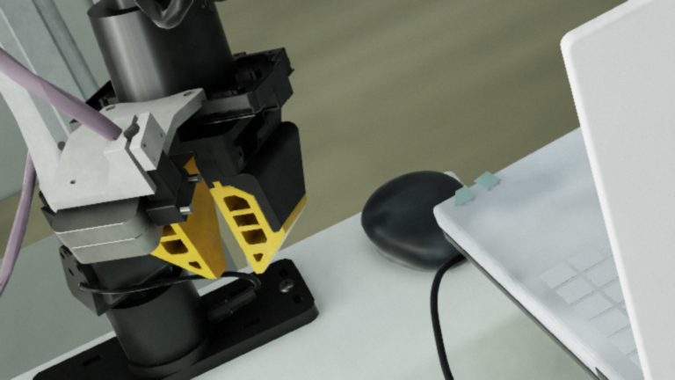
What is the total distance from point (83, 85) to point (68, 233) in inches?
11.98

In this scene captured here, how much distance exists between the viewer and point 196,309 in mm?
1099

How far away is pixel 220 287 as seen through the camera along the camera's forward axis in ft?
3.867

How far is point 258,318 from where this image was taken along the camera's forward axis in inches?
44.06

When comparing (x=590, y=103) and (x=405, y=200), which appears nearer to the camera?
(x=590, y=103)

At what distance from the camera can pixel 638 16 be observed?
24.40 inches

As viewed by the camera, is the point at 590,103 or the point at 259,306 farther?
the point at 259,306

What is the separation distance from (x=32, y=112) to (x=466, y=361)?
0.307 m

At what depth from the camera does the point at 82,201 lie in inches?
27.56

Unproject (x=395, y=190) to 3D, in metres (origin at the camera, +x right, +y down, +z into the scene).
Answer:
(0.040, 0.000, 1.150)

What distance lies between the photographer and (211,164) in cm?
74.1

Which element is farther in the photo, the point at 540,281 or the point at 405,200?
the point at 405,200

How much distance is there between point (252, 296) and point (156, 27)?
41.3 cm

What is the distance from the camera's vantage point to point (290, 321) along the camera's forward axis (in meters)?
1.106

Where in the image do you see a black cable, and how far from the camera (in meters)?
(438, 334), 0.902 meters

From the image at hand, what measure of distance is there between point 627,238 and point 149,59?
22.4 centimetres

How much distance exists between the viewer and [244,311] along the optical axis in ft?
3.701

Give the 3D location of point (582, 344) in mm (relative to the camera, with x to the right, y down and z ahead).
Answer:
(123, 78, 830)
